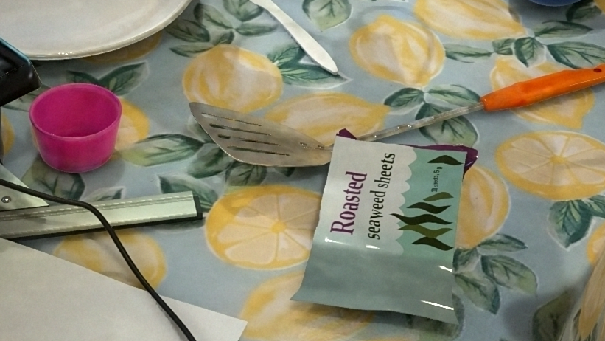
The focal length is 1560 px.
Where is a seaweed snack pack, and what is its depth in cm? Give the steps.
Pixel: (396, 190)
Endpoints: (319, 213), (456, 233)
Apparent size = √((456 - 319)² + (233 - 213)²) = 138 px
True size ≈ 8.0 cm
Distance from the camera = focal length · true size / apparent size = 1560 · 8.0 / 138 = 90.4 cm
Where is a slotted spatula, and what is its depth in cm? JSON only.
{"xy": [280, 133], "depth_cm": 102.0}
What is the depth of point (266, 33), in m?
1.138
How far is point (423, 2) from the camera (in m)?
1.179
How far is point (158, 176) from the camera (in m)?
1.001
